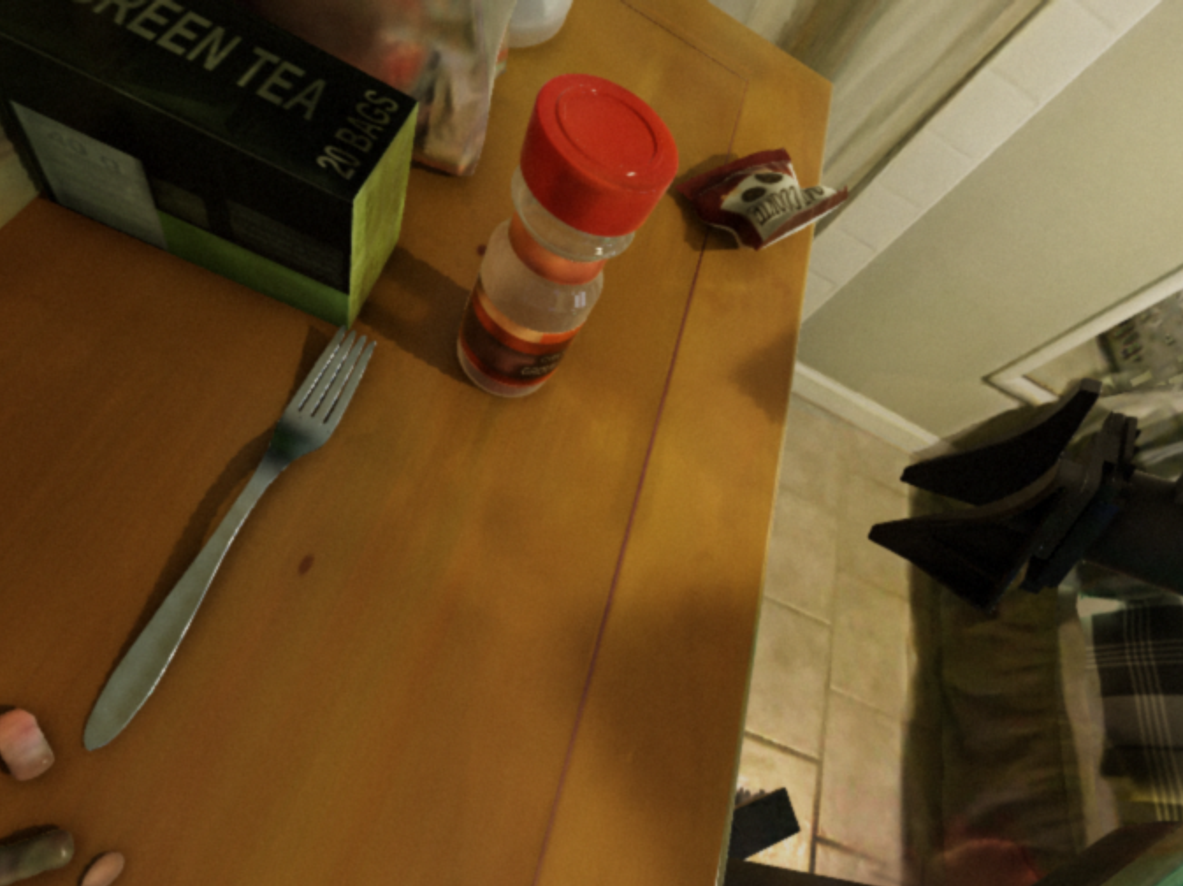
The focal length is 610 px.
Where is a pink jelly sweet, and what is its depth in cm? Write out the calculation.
Location: (20, 748)
Endpoints: (4, 713), (35, 776)
Span in the image = sqrt((35 - 4)**2 + (776 - 713)**2) = 70 px
Real span ~ 2.2 cm
Distance = focal length * real span / span in the image = 610 * 2.2 / 70 = 19.2 cm
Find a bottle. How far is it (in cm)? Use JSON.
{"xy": [542, 252], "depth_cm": 23.0}
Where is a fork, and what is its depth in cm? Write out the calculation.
Location: (130, 675)
Endpoints: (94, 750), (364, 335)
Span in the image = sqrt((364 - 94)**2 + (750 - 335)**2) = 495 px
Real span ~ 18.9 cm
Distance = focal length * real span / span in the image = 610 * 18.9 / 495 = 23.3 cm
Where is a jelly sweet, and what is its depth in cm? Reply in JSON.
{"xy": [7, 867], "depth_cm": 18.3}
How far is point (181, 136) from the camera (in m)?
0.220
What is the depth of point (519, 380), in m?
0.293
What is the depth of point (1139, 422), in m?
1.297
